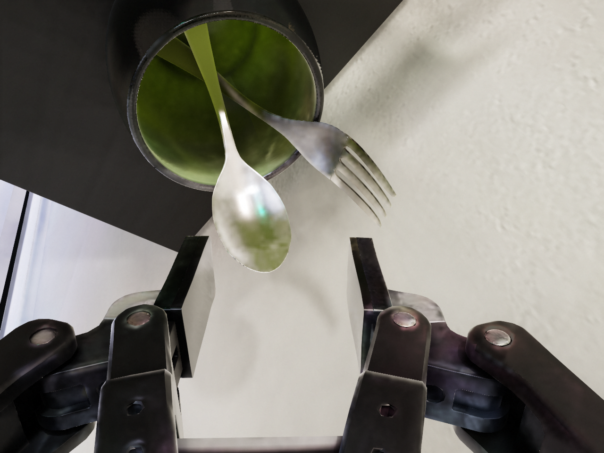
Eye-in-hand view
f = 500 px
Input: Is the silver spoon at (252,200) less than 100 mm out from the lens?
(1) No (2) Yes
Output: 1
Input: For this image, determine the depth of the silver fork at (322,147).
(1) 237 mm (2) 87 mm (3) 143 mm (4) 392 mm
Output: 1
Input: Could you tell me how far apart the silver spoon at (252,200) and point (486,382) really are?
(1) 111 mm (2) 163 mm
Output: 2
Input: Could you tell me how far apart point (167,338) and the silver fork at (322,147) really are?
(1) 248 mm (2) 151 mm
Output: 2
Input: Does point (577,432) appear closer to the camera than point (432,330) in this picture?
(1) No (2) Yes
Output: 2
